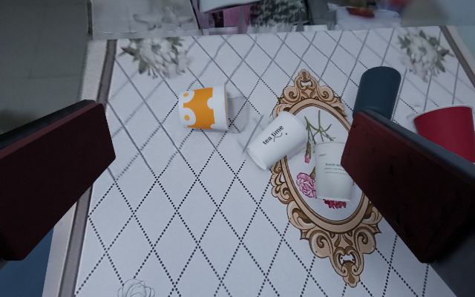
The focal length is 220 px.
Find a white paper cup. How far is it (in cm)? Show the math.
Pixel: (285, 139)
Endpoints: (256, 163), (299, 120)
Span in pixels = sqrt((299 - 256)**2 + (163 - 120)**2) = 61 px
Physical span ~ 10.7 cm
Distance = focal length * physical span / span in pixels = 220 * 10.7 / 61 = 38.6 cm
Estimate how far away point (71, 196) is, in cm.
6.0
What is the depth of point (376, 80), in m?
0.42
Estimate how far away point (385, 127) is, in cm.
6.4
